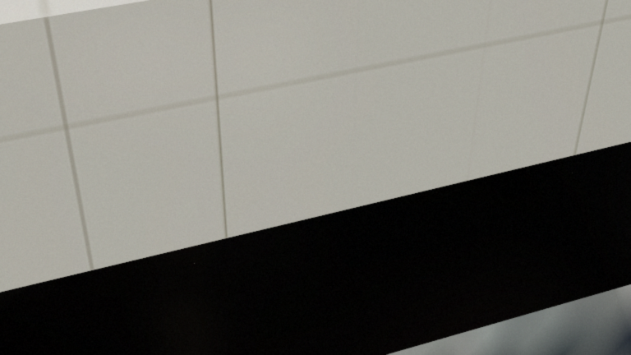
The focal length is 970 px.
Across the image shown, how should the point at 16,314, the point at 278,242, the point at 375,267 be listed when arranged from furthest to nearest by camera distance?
the point at 375,267, the point at 278,242, the point at 16,314

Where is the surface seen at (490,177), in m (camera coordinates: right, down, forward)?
(0.491, -0.001, 2.719)

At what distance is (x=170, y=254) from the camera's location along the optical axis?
2.460 meters

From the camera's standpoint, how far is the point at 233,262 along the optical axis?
255.5 centimetres

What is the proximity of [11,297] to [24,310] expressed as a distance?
56mm

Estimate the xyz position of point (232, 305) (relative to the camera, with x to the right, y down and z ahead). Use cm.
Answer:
(-22.7, 34.8, 264.6)

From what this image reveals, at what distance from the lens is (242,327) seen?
271.2 centimetres

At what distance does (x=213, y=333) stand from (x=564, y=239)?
1.125 m

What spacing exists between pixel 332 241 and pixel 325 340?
387 millimetres

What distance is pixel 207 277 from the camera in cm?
255.2

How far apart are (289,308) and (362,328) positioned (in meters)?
0.282

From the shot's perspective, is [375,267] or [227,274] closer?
[227,274]

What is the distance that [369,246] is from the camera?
270.4cm

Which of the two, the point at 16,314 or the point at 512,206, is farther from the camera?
the point at 512,206

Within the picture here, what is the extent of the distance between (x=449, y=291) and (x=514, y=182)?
0.411 meters

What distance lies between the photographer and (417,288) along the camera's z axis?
2.886 meters

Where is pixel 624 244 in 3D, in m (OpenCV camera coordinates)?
(0.995, 0.215, 3.128)

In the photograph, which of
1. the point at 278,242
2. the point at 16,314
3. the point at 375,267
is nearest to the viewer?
the point at 16,314

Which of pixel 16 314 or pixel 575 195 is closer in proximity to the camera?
pixel 16 314

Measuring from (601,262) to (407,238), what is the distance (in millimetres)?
776

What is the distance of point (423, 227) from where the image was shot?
8.987ft

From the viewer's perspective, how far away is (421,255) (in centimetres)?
280.7

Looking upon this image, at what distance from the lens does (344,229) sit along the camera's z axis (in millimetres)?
2632
